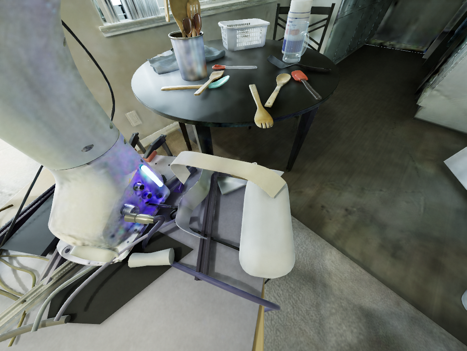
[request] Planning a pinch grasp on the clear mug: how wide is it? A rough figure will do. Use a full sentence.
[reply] From the image, the width of the clear mug is estimated at 12 centimeters.
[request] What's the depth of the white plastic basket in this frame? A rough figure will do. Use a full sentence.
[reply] From the lens, the white plastic basket is about 94 centimeters away.
